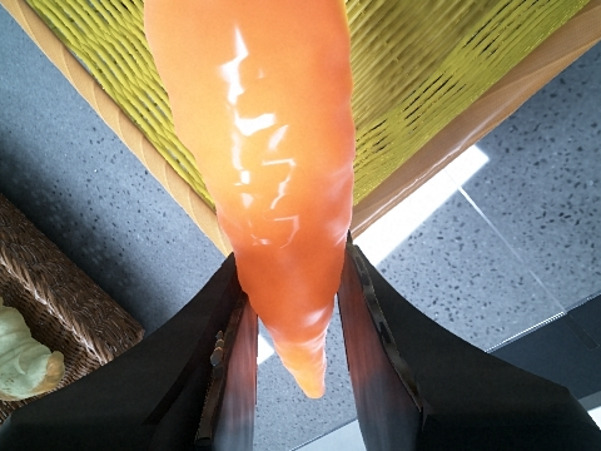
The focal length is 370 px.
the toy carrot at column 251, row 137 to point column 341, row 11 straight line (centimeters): 2.8
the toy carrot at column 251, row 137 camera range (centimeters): 6.7
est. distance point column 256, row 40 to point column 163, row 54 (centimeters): 1.8
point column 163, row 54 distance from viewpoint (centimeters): 6.5
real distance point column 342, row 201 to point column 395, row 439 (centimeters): 4.7
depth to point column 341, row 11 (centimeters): 6.7
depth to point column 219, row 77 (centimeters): 6.2
